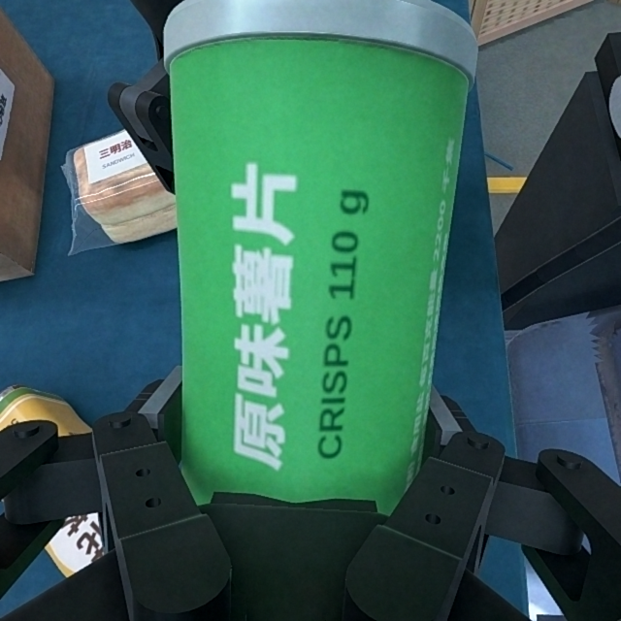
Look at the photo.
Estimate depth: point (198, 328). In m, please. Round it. 0.11 meters
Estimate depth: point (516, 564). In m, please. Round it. 0.28 meters
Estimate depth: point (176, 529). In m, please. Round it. 0.06 meters
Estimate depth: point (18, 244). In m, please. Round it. 0.38 meters
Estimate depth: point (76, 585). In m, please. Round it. 0.06 meters
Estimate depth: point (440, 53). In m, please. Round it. 0.09 meters
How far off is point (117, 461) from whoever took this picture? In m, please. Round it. 0.08 meters
